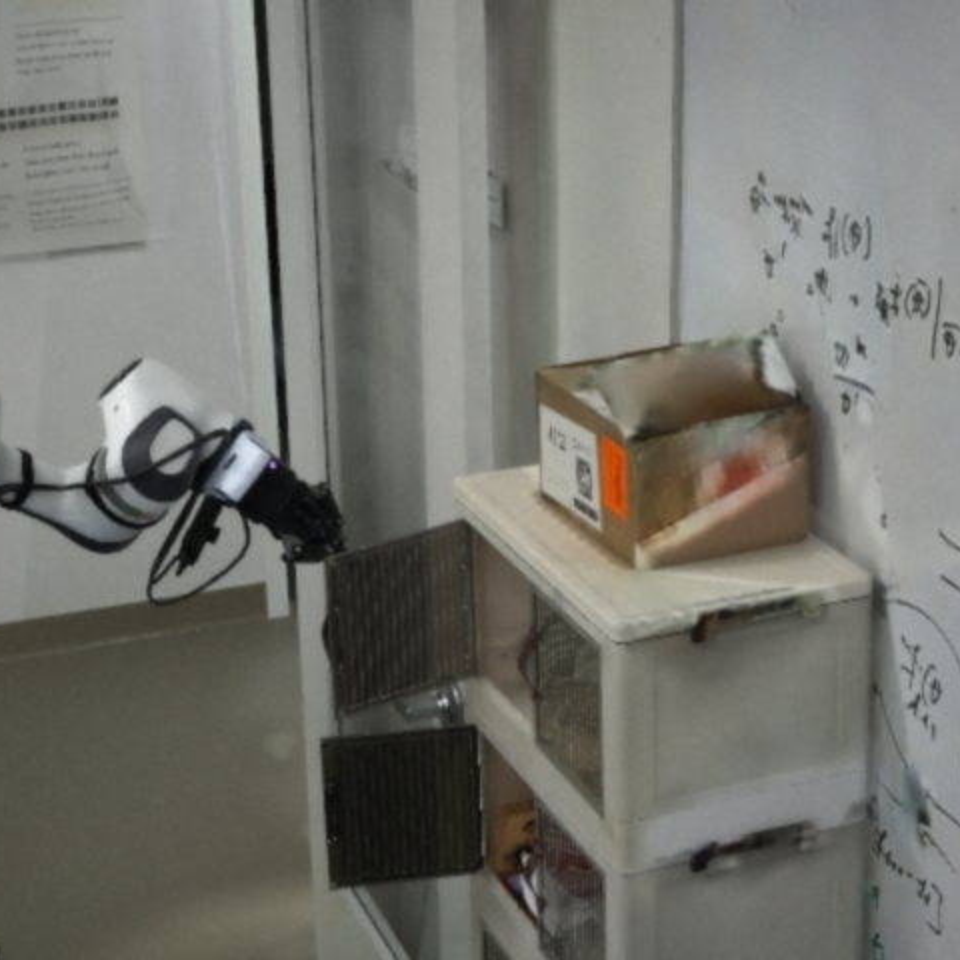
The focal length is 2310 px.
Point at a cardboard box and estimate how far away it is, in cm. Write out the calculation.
Location: (723, 409)
Opposite edges: (655, 348), (695, 561)
Size in the image = √((695 − 655)² + (561 − 348)²) = 217 px
Physical size ≈ 23.2 cm
Depth = focal length × physical size ÷ size in the image = 2310 × 23.2 ÷ 217 = 247.0 cm
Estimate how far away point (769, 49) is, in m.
2.49
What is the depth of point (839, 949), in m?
2.55
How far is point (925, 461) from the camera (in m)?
2.30
